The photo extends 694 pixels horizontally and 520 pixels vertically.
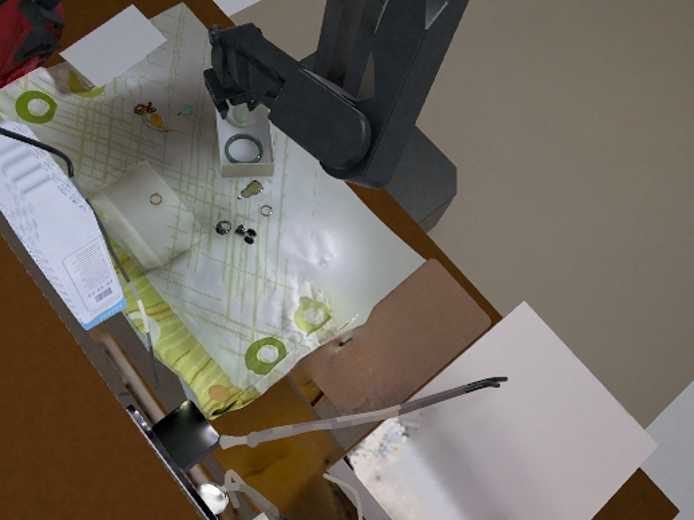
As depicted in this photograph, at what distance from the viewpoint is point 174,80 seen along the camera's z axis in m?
1.346

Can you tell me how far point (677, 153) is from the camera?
2.467 meters

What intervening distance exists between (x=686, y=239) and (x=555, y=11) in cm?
98.4

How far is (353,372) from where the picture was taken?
1.149 m

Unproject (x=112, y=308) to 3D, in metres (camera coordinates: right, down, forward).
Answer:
(-0.346, 0.071, 1.007)

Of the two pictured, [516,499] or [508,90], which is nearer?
[516,499]

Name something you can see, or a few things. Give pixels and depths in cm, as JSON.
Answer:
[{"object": "brown cardboard sheet", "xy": [431, 308], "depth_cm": 121.9}, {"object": "white flat rectangle", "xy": [100, 58], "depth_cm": 128.3}, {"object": "black power adapter", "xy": [190, 440], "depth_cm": 79.3}, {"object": "white cardboard box", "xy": [226, 131], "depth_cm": 132.1}, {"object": "white printed packaging", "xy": [76, 234], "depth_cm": 76.7}]

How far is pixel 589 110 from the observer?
247.5 centimetres

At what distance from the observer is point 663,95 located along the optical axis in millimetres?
2562

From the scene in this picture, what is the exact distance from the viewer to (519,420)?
105.5 cm

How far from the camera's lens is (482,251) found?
217.6 centimetres

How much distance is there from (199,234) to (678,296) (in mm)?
1670

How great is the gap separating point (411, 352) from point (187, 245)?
0.437m

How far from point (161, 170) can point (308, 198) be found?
277mm

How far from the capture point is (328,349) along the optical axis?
1.157 metres

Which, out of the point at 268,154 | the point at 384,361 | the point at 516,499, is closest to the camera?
the point at 516,499

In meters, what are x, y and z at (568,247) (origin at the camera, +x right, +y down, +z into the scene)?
(0.712, -0.038, 2.237)

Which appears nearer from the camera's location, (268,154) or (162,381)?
(268,154)
